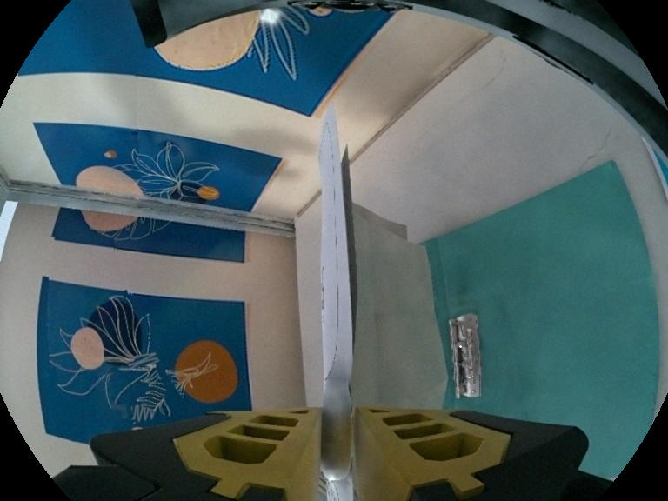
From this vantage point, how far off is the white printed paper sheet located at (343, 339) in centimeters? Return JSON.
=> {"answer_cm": 8.8}
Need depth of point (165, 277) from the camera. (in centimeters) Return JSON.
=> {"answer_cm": 53.6}
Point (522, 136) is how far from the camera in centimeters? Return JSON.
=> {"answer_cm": 20.8}
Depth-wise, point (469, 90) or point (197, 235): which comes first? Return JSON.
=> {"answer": "point (469, 90)"}
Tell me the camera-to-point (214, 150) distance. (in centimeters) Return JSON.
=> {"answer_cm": 44.2}
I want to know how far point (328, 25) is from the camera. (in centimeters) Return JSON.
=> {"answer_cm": 23.8}
